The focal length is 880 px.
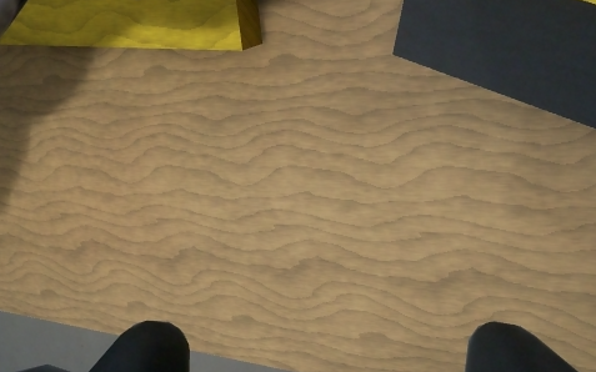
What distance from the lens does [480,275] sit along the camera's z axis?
29.5cm

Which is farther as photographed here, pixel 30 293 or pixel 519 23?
pixel 30 293

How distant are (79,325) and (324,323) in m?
0.15

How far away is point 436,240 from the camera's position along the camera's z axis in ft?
0.98

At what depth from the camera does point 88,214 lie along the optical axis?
40.5 centimetres

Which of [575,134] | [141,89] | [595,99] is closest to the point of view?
[595,99]

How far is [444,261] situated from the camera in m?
0.30

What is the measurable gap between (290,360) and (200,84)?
11.7cm

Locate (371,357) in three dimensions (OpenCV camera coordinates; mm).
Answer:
(28, 65, 334)

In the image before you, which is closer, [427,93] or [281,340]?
[427,93]

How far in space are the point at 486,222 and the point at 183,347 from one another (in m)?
0.19

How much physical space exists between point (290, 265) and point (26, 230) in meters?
0.16

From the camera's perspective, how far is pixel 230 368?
1556mm

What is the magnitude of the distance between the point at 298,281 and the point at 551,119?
0.409ft

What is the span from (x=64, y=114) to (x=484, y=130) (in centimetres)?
19.8

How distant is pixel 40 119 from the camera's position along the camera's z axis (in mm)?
402

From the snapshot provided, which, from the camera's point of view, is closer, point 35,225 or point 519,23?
point 519,23

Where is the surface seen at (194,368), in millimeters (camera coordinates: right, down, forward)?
(-189, 334, 1614)

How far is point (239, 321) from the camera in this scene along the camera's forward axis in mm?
370

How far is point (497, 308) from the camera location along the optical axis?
295mm

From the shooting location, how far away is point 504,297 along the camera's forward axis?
0.958 feet

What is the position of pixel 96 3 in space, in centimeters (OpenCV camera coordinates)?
(-7.7, -7.0, 33.9)

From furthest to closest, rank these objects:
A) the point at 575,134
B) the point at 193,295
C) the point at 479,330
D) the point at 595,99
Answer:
the point at 193,295 → the point at 575,134 → the point at 595,99 → the point at 479,330
